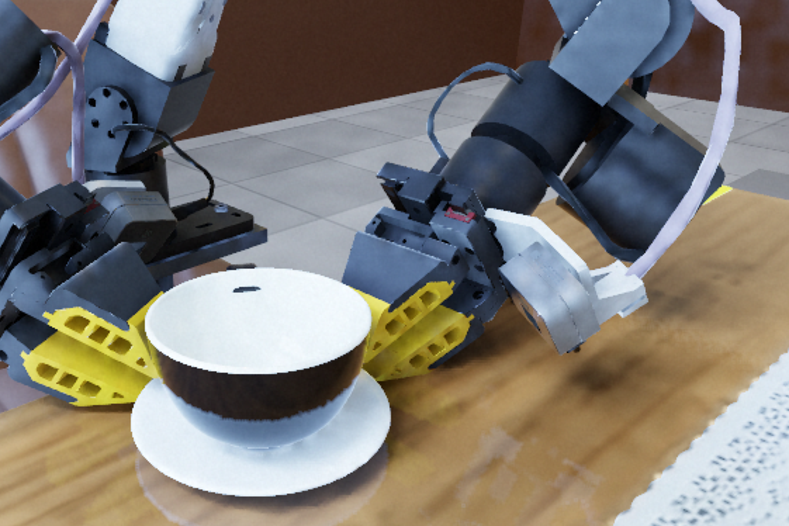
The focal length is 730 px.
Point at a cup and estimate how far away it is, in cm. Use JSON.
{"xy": [253, 362], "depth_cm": 39.1}
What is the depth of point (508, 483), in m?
0.339
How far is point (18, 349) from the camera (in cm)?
36.4
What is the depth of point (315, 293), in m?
0.379
